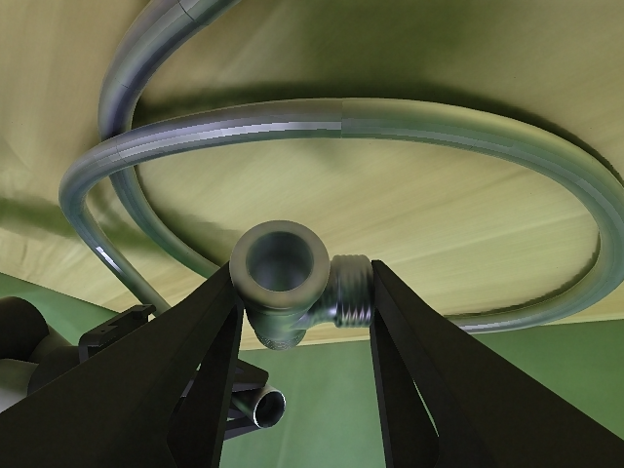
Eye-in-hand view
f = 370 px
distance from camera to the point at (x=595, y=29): 12.0 cm.
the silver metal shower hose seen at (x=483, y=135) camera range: 14.0 cm.
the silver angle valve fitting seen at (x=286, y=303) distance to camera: 9.1 cm.
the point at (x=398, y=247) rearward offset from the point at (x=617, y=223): 8.3 cm.
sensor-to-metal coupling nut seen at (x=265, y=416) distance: 23.3 cm.
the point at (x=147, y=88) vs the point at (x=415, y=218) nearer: The point at (x=147, y=88).
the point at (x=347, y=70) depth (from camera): 14.5 cm.
